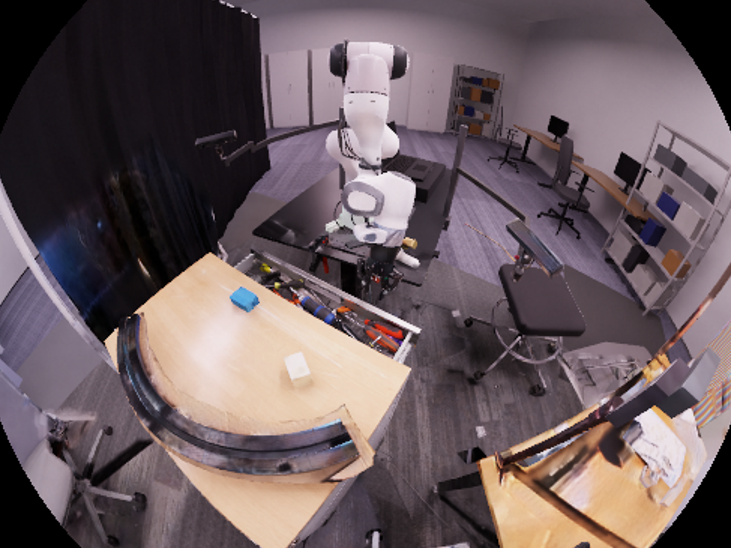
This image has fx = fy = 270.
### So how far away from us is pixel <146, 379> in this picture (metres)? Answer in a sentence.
The camera's distance to pixel <146, 379> comes out to 0.387 meters.

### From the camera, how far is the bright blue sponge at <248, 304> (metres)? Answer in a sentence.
The range from the camera to the bright blue sponge at <248, 304> is 0.606 meters.

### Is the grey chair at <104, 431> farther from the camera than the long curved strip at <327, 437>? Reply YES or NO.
YES

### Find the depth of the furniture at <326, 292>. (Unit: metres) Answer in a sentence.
Relative to the camera, the furniture at <326, 292> sits at a depth of 0.810 meters.

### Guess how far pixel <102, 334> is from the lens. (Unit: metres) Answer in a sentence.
Seen from the camera, pixel <102, 334> lies at a depth of 0.716 meters.

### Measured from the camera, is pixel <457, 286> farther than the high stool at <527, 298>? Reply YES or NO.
YES

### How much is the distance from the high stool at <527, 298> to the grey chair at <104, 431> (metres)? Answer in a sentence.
The 3D distance between the high stool at <527, 298> and the grey chair at <104, 431> comes to 2.503 meters.

